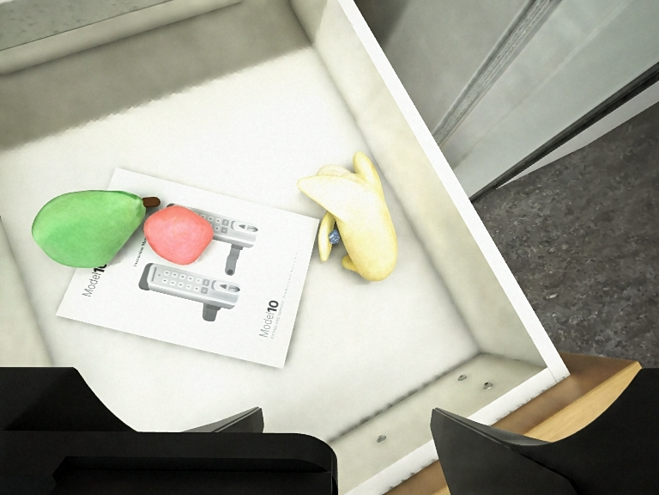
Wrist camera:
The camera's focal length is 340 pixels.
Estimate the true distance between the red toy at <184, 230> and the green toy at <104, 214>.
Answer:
approximately 7 cm
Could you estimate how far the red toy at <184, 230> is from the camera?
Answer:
approximately 29 cm
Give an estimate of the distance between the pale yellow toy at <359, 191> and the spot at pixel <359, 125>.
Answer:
approximately 11 cm
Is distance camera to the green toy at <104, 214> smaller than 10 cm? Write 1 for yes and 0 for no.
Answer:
0
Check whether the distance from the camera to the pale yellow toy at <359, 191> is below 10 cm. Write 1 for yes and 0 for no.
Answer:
0
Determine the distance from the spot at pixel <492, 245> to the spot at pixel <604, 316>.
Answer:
approximately 120 cm
